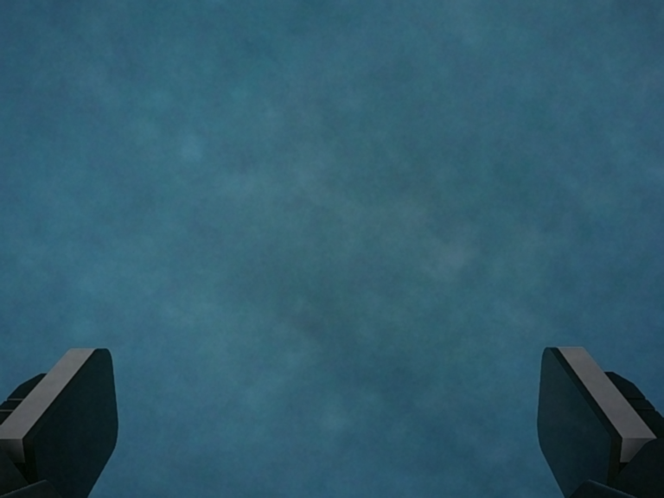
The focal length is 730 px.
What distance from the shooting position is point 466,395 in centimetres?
28.0

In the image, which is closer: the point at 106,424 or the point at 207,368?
the point at 106,424

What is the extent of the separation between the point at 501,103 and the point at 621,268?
0.078 meters

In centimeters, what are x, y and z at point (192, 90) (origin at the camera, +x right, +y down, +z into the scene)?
(-5.1, -5.8, 26.4)

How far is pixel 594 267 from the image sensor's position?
27.5 centimetres

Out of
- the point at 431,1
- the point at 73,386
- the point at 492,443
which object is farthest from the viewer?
the point at 492,443

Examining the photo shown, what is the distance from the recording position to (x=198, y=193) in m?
0.268

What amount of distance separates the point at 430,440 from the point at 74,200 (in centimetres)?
16.3

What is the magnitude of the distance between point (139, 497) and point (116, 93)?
15.4cm

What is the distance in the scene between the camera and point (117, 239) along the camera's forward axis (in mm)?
270

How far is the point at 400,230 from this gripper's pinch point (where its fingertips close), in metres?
0.128

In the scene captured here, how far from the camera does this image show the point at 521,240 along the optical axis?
273 mm

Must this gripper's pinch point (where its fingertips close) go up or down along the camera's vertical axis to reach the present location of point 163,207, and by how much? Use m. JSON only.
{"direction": "up", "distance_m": 0.042}

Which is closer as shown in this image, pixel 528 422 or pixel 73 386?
pixel 73 386

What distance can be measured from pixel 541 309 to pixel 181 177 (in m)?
0.144

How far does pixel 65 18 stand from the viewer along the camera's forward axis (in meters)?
0.260

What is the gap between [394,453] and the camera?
28.2 cm

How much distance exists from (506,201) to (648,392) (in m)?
0.093

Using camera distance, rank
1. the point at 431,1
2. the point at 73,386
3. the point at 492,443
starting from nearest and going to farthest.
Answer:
the point at 73,386, the point at 431,1, the point at 492,443

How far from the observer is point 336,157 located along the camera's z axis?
0.879 ft

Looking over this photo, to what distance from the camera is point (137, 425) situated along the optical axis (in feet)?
0.914

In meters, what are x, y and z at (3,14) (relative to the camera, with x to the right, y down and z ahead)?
(-0.117, -0.084, 0.259)

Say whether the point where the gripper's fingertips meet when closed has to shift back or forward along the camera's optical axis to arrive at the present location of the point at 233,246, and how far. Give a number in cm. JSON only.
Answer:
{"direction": "forward", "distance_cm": 12.0}

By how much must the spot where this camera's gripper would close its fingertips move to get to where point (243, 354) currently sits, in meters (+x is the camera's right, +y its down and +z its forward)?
(-0.033, 0.013, 0.125)

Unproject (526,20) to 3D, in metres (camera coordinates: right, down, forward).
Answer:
(0.070, -0.083, 0.263)

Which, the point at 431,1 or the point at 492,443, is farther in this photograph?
the point at 492,443

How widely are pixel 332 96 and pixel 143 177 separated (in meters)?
0.075
